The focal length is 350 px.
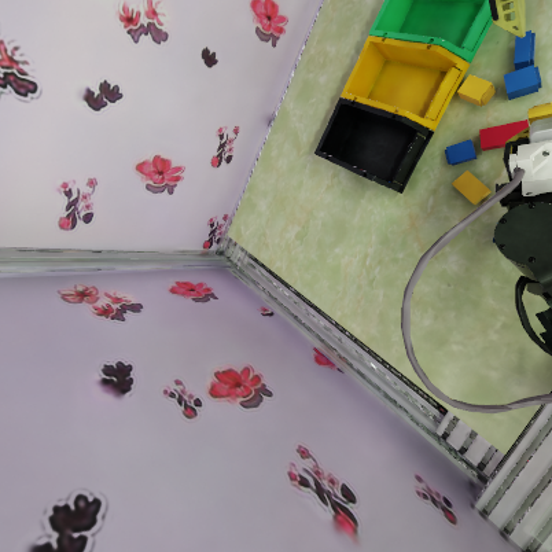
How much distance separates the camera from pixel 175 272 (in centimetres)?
85.9

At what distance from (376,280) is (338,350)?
0.20 m

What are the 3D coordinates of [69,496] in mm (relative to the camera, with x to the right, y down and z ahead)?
(-205, 204, 387)

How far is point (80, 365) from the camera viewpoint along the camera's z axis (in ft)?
1.69

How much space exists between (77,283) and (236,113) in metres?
0.50

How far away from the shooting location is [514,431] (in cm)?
58.6

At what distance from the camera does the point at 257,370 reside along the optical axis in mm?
681

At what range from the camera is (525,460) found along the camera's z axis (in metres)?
0.59

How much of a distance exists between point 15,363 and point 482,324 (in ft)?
2.24

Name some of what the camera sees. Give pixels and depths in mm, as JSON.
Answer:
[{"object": "black container", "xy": [352, 132], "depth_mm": 693}, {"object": "yellow-orange container", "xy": [401, 91], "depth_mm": 624}]

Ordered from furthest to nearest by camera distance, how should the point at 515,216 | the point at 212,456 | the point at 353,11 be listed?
the point at 353,11, the point at 212,456, the point at 515,216

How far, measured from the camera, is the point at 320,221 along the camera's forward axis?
75.9cm

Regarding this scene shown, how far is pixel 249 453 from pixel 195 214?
553mm

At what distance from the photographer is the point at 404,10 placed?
0.59 metres

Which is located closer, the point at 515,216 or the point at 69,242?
the point at 515,216

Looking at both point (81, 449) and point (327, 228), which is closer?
point (81, 449)

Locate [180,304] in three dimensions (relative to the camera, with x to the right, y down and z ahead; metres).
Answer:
(-0.204, 0.038, 0.753)

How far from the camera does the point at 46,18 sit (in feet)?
1.46
